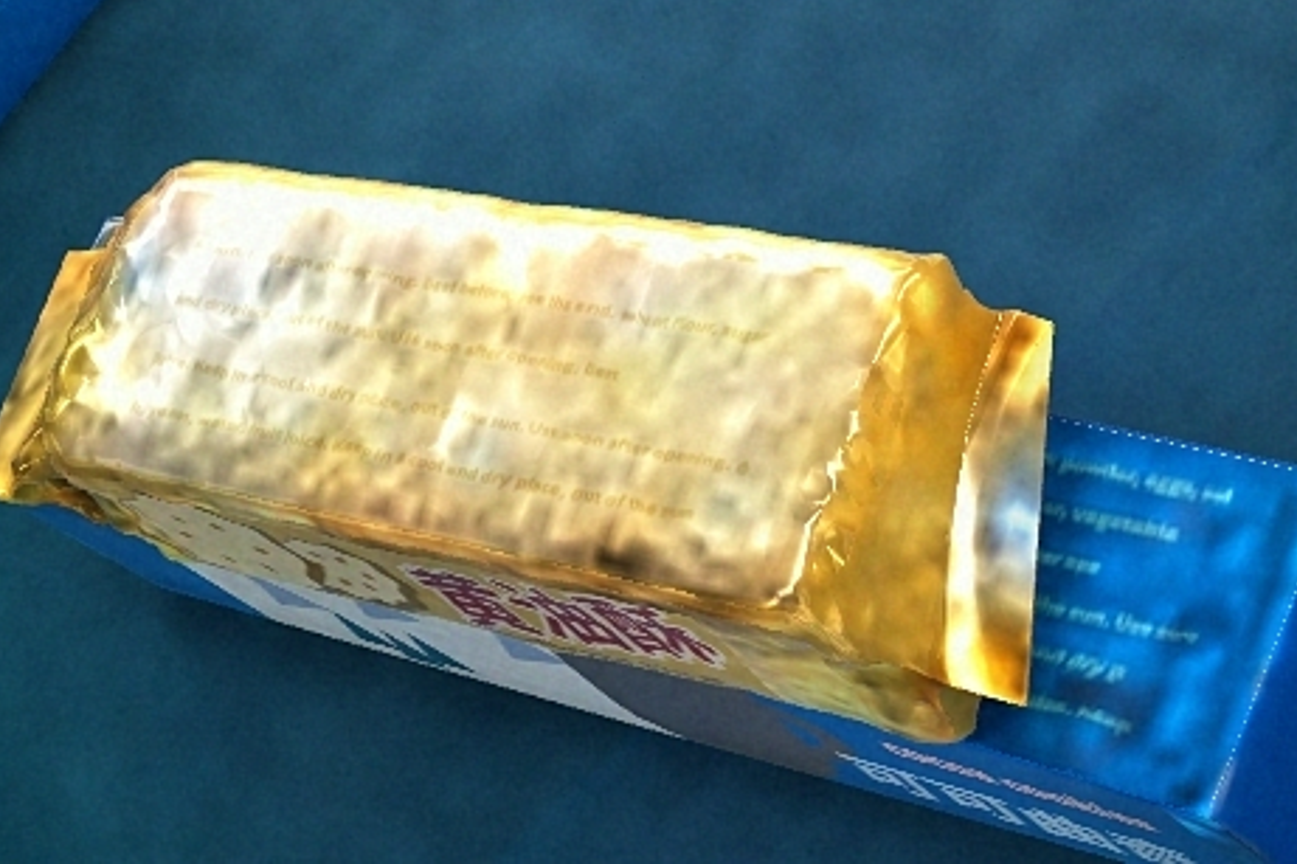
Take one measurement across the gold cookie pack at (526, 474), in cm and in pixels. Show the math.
Real size ~ 6.6 cm
Endpoints: (489, 630), (591, 211)
Apparent size = sqrt((591 - 489)**2 + (630 - 211)**2) = 431 px
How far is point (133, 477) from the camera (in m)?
0.540
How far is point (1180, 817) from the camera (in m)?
0.481
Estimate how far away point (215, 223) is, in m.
0.550
